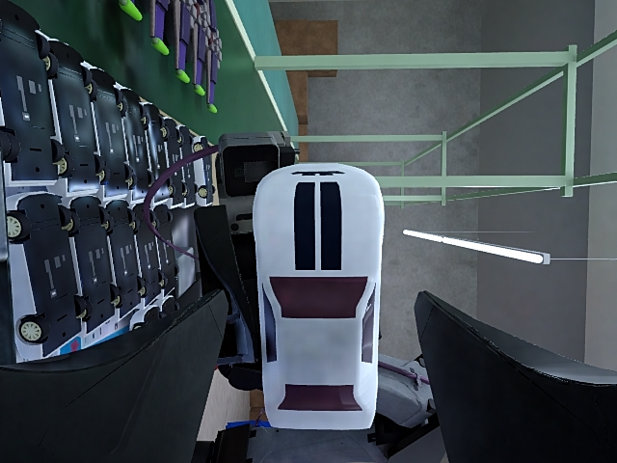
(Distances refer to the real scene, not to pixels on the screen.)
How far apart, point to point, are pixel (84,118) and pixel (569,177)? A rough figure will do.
159cm.
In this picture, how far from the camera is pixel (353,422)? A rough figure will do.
18cm.
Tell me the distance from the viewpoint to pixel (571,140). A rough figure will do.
141cm.
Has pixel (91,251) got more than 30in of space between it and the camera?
No.
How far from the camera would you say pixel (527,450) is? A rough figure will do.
7cm.
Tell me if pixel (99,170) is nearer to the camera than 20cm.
No.
